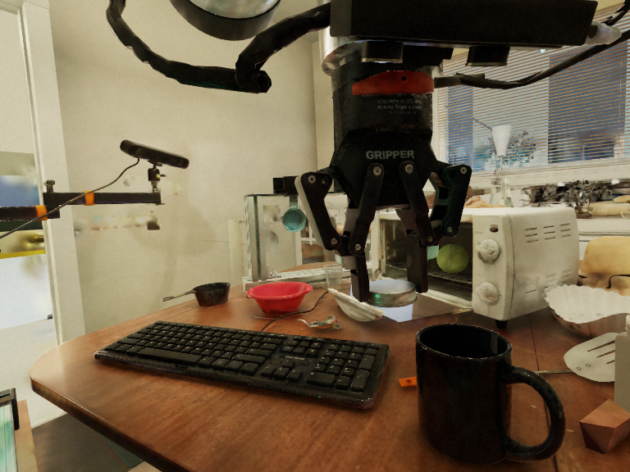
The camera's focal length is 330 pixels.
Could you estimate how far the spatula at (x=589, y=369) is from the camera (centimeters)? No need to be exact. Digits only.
41

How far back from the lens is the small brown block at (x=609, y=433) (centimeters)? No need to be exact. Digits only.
29

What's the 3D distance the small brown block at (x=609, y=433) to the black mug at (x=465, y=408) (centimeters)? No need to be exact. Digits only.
14

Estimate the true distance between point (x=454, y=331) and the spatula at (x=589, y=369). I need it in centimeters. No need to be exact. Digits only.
21

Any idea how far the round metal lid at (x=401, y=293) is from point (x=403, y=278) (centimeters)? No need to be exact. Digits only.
65

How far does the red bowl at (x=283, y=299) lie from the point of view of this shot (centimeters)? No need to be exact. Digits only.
68

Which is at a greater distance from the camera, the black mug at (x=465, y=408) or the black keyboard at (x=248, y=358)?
black keyboard

